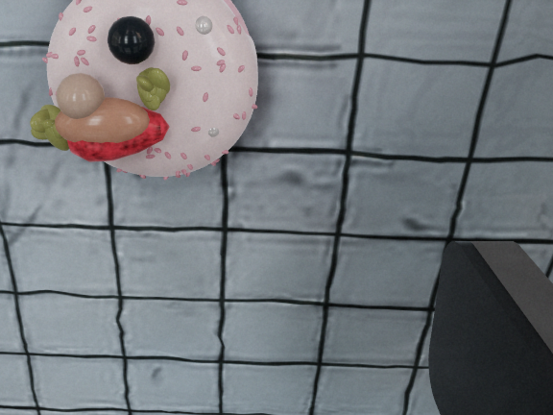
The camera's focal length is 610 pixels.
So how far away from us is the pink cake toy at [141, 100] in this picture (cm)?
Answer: 18.1
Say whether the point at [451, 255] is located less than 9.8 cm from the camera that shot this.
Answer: Yes
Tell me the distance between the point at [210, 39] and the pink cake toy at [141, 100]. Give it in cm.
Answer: 2.7
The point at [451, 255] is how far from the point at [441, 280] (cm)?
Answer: 0.5
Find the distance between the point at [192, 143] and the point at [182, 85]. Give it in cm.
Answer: 2.0
